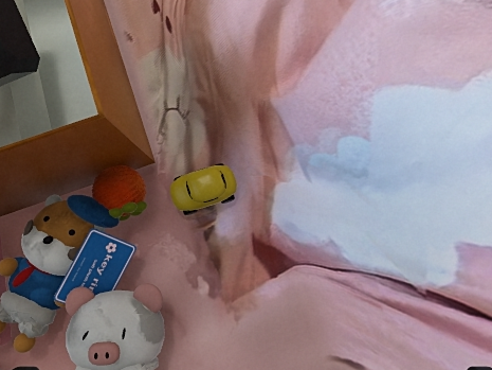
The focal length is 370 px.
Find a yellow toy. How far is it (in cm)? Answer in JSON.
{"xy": [217, 178], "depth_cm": 28.6}
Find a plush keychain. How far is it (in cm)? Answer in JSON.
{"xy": [55, 256], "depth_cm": 25.9}
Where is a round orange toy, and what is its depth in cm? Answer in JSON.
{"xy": [125, 200], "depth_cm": 27.3}
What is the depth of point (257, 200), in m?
0.307
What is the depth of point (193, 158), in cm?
31.6
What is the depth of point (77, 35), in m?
0.211
